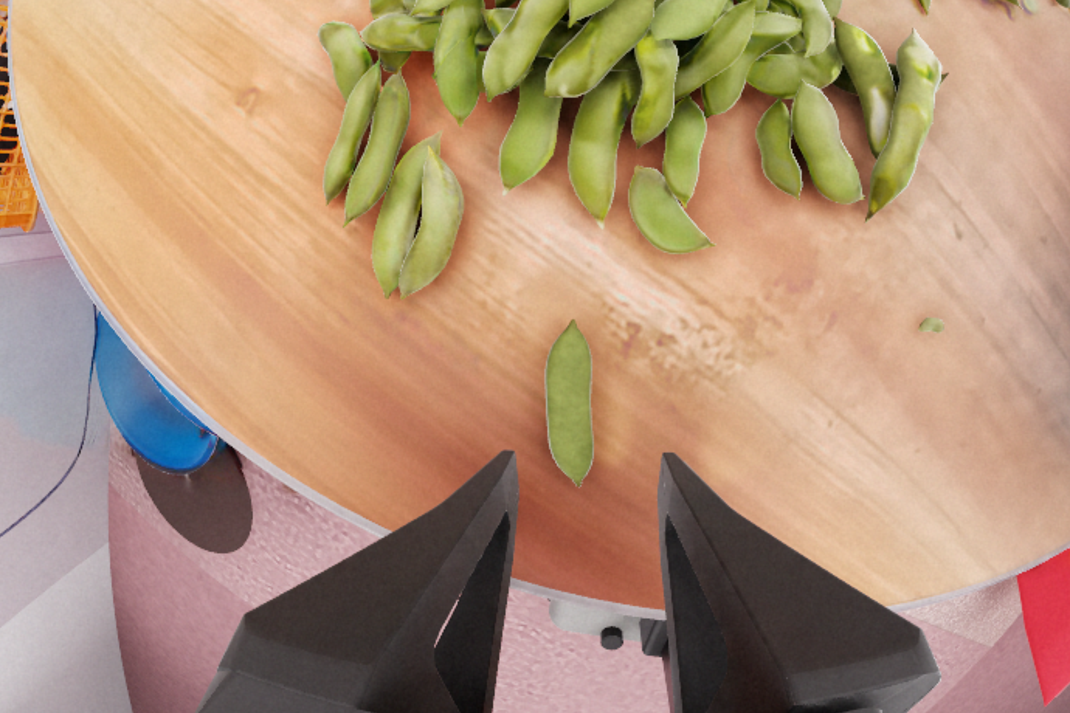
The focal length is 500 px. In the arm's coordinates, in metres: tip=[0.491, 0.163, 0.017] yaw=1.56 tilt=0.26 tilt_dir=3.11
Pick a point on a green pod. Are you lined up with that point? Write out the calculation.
Green pod: at (565, 416)
Where the gripper would land: (589, 427)
Gap right in the picture: about -0.007 m
Gap up in the picture: about 0.005 m
Picture right, in the arm's axes = (cos(yaw), sin(yaw)) = (cos(1.56), sin(1.56)) = (0.011, 1.000)
Picture up, in the arm's axes = (-sin(yaw), cos(yaw)) = (-1.000, 0.011)
Move = gap right * picture right + gap up * picture up = -0.007 * (0.011, 1.000) + 0.005 * (-1.000, 0.011) = (-0.005, -0.007) m
Target = tip + move = (0.491, 0.163) + (-0.005, -0.007) = (0.486, 0.156) m
Distance to move = sqrt((-0.005)^2 + (-0.007)^2) = 0.009 m
Lined up (within 0.02 m)? 0.009 < 0.02, so yes
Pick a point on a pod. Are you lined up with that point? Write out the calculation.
Pod: at (417, 27)
Where the gripper would land: (589, 427)
Gap right in the picture: about -0.047 m
Gap up in the picture: about 0.112 m
Picture right, in the arm's axes = (cos(yaw), sin(yaw)) = (cos(1.56), sin(1.56)) = (0.011, 1.000)
Picture up, in the arm's axes = (-sin(yaw), cos(yaw)) = (-1.000, 0.011)
Move = gap right * picture right + gap up * picture up = -0.047 * (0.011, 1.000) + 0.112 * (-1.000, 0.011) = (-0.113, -0.046) m
Target = tip + move = (0.491, 0.163) + (-0.113, -0.046) = (0.378, 0.117) m
Distance to move = sqrt((-0.113)^2 + (-0.046)^2) = 0.122 m
Lined up (within 0.02 m)? 0.122 >= 0.02, so no
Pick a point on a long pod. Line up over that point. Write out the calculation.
Long pod: at (914, 51)
Where the gripper would land: (589, 427)
Gap right in the picture: about 0.091 m
Gap up in the picture: about 0.115 m
Picture right, in the arm's axes = (cos(yaw), sin(yaw)) = (cos(1.56), sin(1.56)) = (0.011, 1.000)
Picture up, in the arm's axes = (-sin(yaw), cos(yaw)) = (-1.000, 0.011)
Move = gap right * picture right + gap up * picture up = 0.091 * (0.011, 1.000) + 0.115 * (-1.000, 0.011) = (-0.114, 0.092) m
Target = tip + move = (0.491, 0.163) + (-0.114, 0.092) = (0.377, 0.255) m
Distance to move = sqrt((-0.114)^2 + 0.092^2) = 0.146 m
Lined up to begin with (within 0.02 m)? 0.146 >= 0.02, so no
